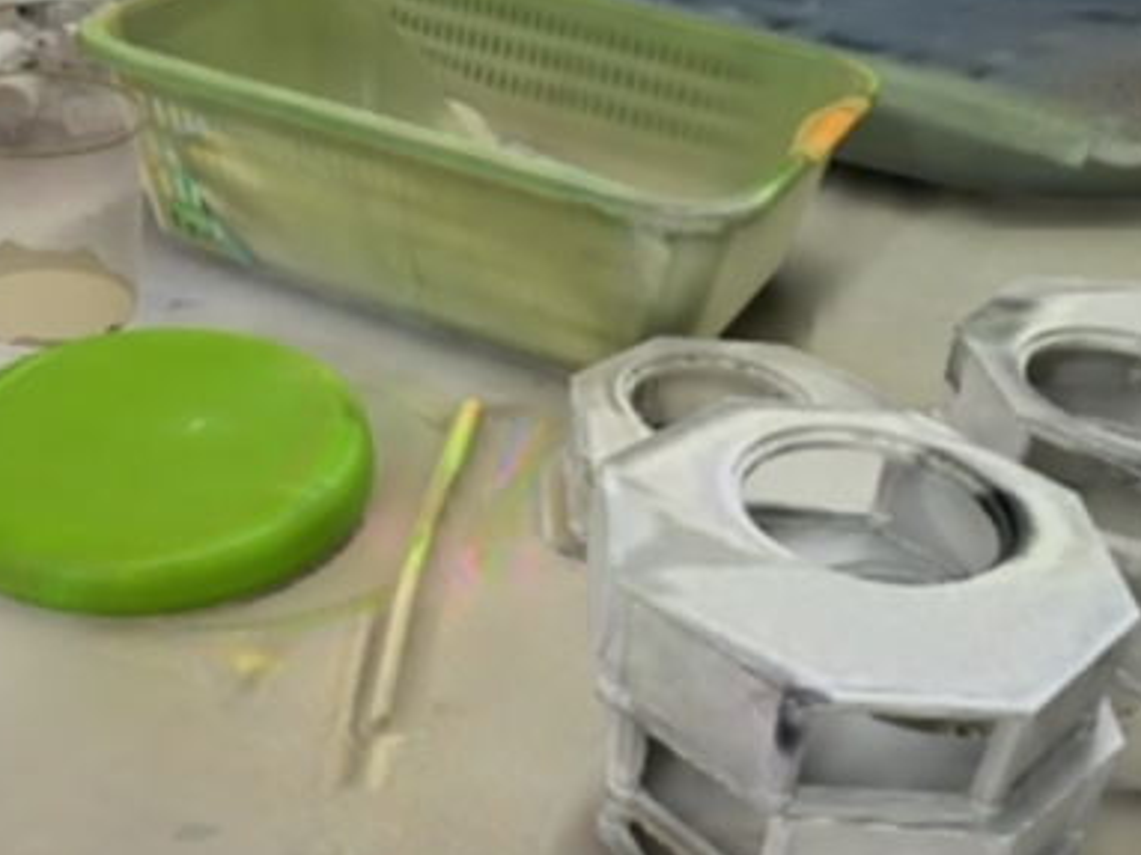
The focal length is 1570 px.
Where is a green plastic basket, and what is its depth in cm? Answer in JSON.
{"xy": [251, 96], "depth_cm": 58.3}
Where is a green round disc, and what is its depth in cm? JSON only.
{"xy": [105, 496], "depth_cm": 48.6}
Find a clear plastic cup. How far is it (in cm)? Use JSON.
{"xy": [19, 213], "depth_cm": 54.8}
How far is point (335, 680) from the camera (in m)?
0.455
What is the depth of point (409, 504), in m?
0.532
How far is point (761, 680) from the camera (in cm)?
31.7
